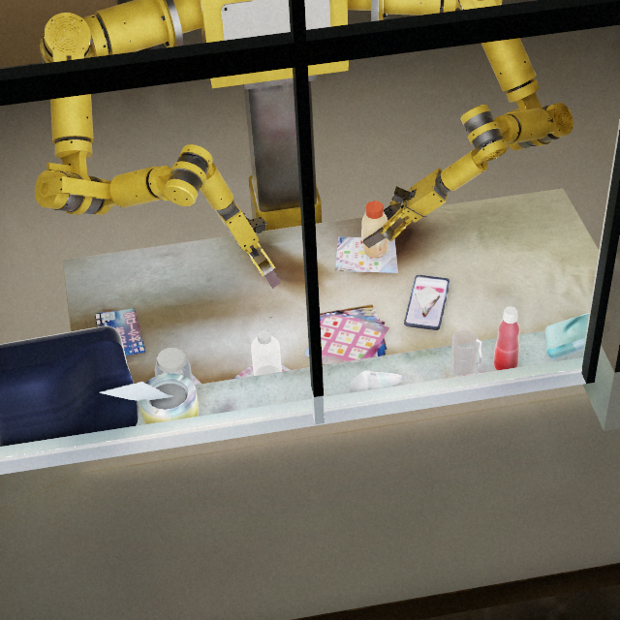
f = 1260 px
Relative to the camera, the red bottle seen at column 511, row 338 sits at a depth of 2.34 m.
In the comparison between pixel column 250, row 401 and the phone seen at column 411, row 319, the closer to the camera is pixel column 250, row 401.
Weighing pixel column 458, row 85 against pixel column 416, row 0 for camera distance, the nearer is pixel column 416, row 0.
Looking through the camera, pixel column 501, row 106 is about 4.59 m away.
Pixel column 180, row 110 lies at roughly 4.65 m from the camera.
